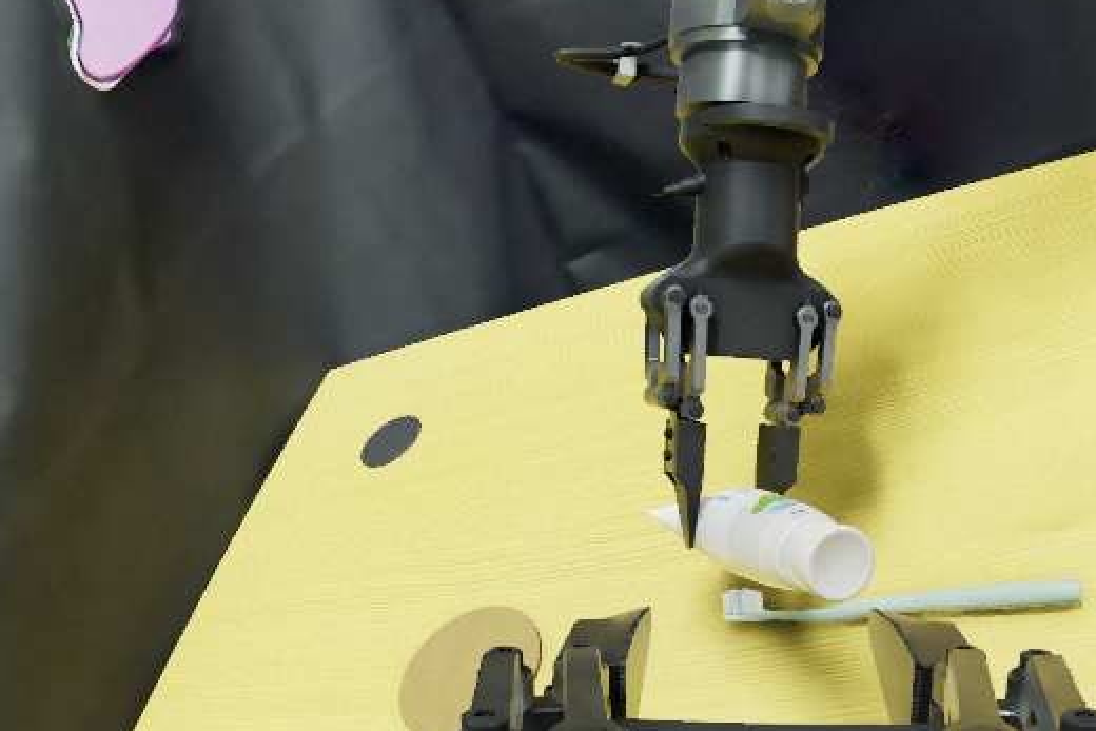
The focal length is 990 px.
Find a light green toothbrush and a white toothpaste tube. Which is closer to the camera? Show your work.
Light green toothbrush: at (1027, 590), depth ≈ 44.3 cm
White toothpaste tube: at (759, 540), depth ≈ 38.2 cm
Depths: 38.2 < 44.3
Closer: white toothpaste tube
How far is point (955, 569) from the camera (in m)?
0.487
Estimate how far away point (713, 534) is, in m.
0.434
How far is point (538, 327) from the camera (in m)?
0.863
